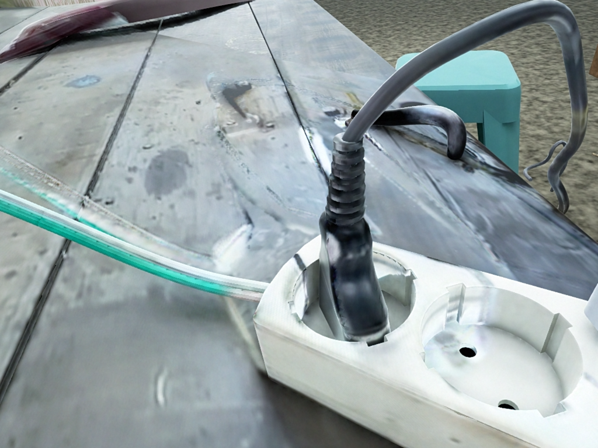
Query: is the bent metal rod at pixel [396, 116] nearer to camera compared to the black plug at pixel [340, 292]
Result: no
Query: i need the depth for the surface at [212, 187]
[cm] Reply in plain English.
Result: In this image, the depth of the surface at [212, 187] is roughly 24.3 centimeters.
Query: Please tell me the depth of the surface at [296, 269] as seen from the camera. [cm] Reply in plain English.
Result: Relative to the camera, the surface at [296, 269] sits at a depth of 13.9 centimeters.
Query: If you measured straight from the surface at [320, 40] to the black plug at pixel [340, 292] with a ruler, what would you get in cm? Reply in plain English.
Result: A straight line from the surface at [320, 40] to the black plug at pixel [340, 292] would be 42.6 centimeters long.
